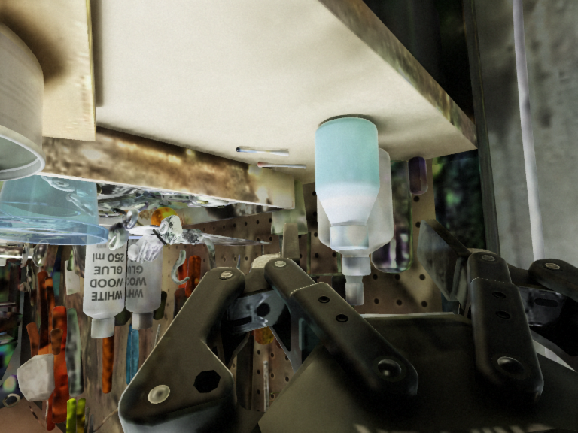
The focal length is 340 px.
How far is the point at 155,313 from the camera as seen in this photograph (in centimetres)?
58.4

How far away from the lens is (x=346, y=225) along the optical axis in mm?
206

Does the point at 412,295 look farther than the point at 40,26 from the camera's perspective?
Yes

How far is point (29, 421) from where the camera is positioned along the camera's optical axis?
0.971m

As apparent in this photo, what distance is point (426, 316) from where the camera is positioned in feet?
0.322

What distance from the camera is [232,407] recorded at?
76mm

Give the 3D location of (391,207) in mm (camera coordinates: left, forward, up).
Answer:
(-79, 264, 7)

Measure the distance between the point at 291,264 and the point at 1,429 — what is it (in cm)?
125.5

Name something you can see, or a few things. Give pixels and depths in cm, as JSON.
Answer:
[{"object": "light blue bottle", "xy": [344, 195], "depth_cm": 20.3}, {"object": "dark purple cylinder", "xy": [416, 177], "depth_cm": 28.4}]

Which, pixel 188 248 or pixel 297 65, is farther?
pixel 188 248

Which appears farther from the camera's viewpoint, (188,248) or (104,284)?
(188,248)

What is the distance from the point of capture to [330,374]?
80 mm

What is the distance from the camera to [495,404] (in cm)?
7.1

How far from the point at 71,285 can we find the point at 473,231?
2.992 feet

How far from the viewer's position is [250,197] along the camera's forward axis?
0.977 ft

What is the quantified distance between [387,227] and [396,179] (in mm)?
61

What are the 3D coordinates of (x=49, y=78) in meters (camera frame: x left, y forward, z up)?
(0.088, 0.125, 0.050)

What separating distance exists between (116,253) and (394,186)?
38.3 cm
